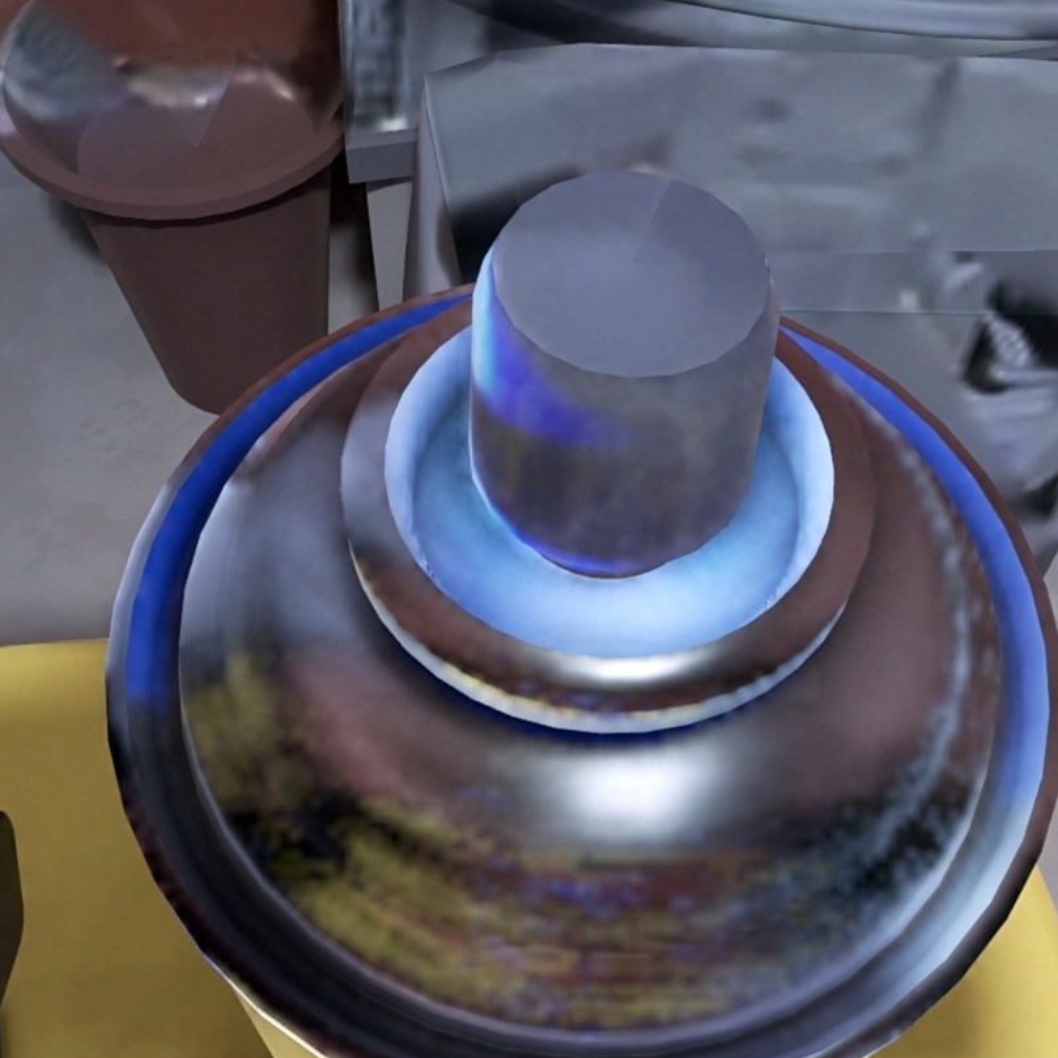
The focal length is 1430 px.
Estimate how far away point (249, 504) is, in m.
0.10
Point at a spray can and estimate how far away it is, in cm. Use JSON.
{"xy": [551, 917], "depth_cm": 8.4}
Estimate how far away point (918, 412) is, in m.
0.12
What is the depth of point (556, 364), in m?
0.07
